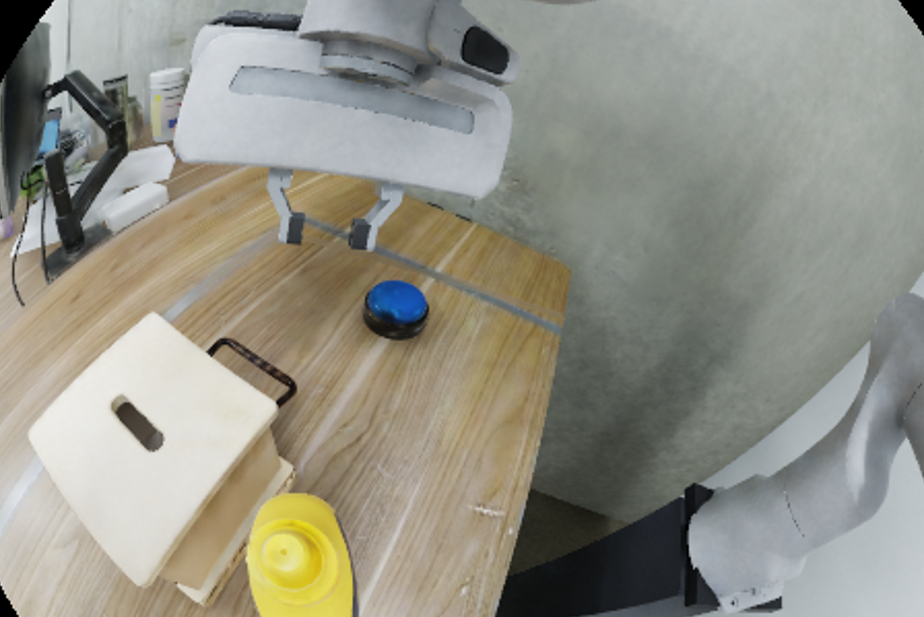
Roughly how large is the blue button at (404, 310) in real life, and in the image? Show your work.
Actual size ~ 8.4 cm
Opposite edges: (360, 310), (429, 310)
Size in the image = 429 - 360 = 69 px
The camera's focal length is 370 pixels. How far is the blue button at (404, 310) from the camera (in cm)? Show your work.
Depth = focal length * actual size / size in the image = 370 * 8.4 / 69 = 45.0 cm
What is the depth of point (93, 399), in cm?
15.3
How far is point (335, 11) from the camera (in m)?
0.121
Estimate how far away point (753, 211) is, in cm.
54.5
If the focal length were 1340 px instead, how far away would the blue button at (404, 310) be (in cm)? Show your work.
Depth = focal length * actual size / size in the image = 1340 * 8.4 / 69 = 163.1 cm
